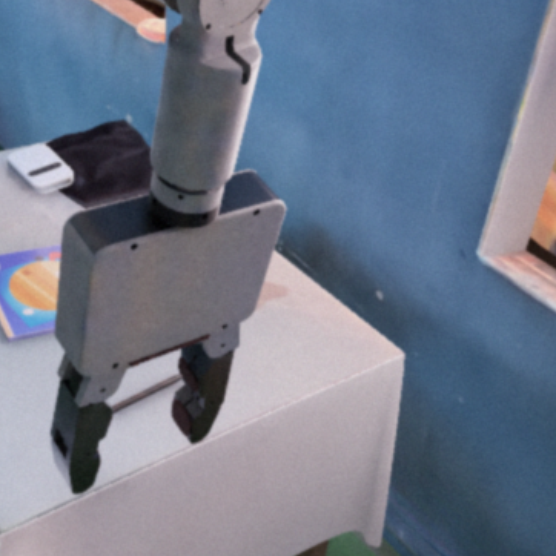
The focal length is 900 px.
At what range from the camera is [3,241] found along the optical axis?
1150 mm

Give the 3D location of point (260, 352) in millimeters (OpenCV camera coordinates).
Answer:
(-20, 85, 1020)

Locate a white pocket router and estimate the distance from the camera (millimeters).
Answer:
[34,172], 1274 millimeters

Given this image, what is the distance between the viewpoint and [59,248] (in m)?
1.138

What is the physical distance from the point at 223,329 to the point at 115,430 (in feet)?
0.801

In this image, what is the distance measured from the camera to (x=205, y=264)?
63.3 centimetres

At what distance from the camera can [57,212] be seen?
1.221 m

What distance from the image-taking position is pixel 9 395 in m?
0.921

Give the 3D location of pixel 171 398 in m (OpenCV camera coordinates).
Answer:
(-0.112, 0.127, 0.941)

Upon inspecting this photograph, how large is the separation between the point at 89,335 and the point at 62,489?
27.4cm

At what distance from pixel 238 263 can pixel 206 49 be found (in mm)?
190

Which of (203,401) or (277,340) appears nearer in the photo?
(203,401)

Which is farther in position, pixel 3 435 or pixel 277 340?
pixel 277 340

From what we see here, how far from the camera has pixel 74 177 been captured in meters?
1.296

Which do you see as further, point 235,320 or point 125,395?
point 125,395

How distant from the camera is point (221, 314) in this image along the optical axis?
0.691m

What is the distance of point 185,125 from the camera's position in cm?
53.2

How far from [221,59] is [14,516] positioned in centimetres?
48.1
